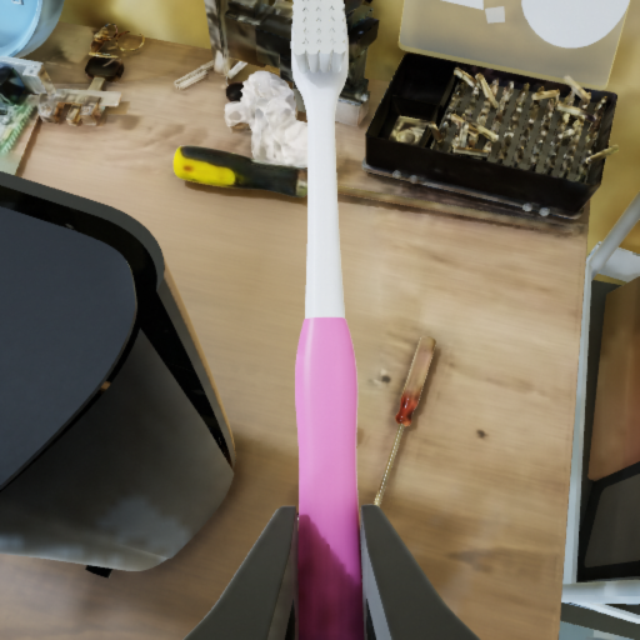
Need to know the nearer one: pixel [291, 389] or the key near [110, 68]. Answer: Pixel [291, 389], it seems.
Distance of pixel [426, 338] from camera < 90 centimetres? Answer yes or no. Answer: Yes
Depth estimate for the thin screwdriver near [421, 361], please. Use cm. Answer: Its depth is about 39.1 centimetres.
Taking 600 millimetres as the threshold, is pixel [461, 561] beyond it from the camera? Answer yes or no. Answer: No
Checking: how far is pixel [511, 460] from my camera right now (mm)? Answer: Pixel [511, 460] sits about 376 millimetres away.
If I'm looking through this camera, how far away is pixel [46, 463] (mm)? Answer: The camera is 159 millimetres from pixel [46, 463].
